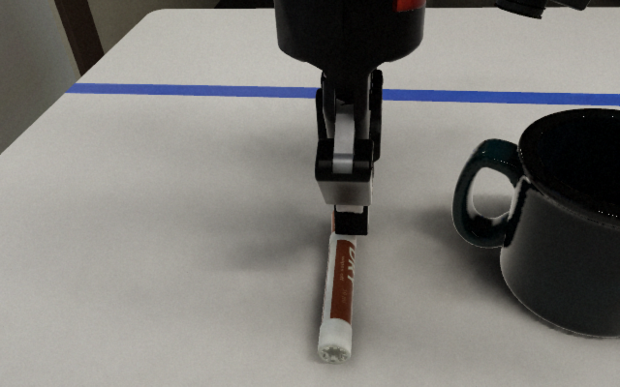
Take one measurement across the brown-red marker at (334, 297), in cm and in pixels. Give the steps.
True size: about 1.6 cm
Edge pixels: (324, 297), (352, 299)
Apparent size = sqrt((352 - 324)^2 + (299 - 297)^2) = 28 px
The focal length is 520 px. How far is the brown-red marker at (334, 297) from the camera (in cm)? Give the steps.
Depth = focal length * true size / apparent size = 520 * 1.6 / 28 = 29.7 cm
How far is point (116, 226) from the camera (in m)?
0.392
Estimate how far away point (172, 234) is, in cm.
38.1
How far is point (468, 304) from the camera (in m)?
0.317
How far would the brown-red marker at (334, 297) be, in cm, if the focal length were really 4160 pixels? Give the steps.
Depth = focal length * true size / apparent size = 4160 * 1.6 / 28 = 237.7 cm
